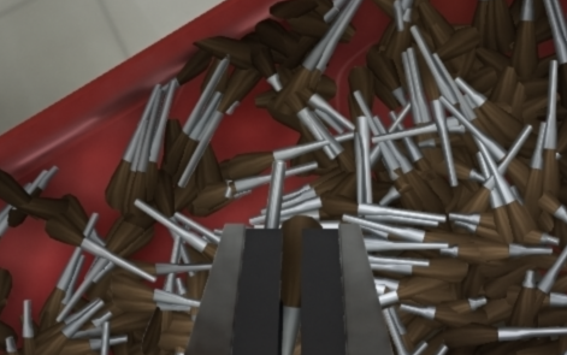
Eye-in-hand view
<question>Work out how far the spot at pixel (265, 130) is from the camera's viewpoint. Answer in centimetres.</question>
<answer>around 40 cm</answer>
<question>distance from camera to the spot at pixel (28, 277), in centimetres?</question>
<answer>around 42 cm</answer>
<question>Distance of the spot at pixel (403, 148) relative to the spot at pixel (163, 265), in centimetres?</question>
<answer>around 10 cm</answer>
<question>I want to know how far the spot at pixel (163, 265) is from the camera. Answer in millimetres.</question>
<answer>around 390 mm</answer>
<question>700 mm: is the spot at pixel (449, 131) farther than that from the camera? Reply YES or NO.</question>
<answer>NO</answer>
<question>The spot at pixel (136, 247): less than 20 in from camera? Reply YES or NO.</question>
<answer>YES</answer>
